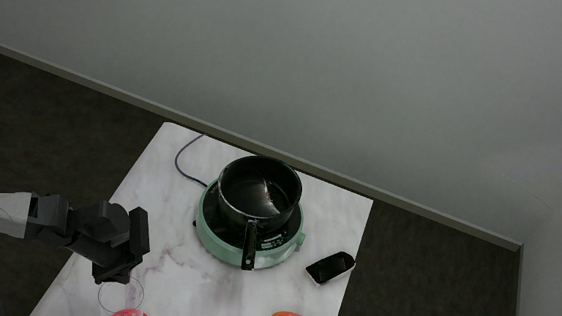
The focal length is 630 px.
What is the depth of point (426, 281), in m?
2.49
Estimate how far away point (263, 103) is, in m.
2.59
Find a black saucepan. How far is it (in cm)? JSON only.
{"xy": [237, 208], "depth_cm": 156.3}
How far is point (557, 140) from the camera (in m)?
2.25
